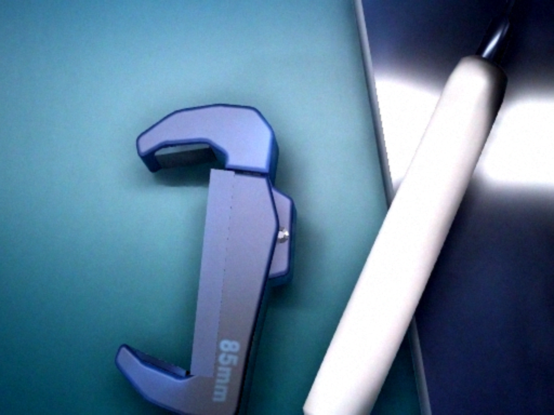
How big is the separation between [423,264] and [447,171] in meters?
0.026

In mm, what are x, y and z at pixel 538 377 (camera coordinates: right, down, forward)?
(71, 46, 449)

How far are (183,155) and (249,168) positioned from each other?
2.1cm

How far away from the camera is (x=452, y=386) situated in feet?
1.476

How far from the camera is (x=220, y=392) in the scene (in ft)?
1.447

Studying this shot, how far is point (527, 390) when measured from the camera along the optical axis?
44.8cm

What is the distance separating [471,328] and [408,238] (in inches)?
1.25

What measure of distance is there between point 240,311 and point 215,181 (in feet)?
0.120

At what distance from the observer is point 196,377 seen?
0.442 metres

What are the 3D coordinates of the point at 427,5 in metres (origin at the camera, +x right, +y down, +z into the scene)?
(0.043, -0.057, 0.471)

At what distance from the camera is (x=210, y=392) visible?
1.448 feet

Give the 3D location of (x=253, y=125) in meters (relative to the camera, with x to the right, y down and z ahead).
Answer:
(-0.006, -0.022, 0.454)

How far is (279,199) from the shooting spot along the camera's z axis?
452 millimetres

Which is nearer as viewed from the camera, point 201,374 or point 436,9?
point 201,374

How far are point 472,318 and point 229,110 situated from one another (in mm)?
87

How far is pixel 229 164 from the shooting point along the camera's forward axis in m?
0.453

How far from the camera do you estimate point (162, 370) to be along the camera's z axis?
44.4 cm

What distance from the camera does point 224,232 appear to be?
1.473 ft

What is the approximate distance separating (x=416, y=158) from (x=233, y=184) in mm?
50
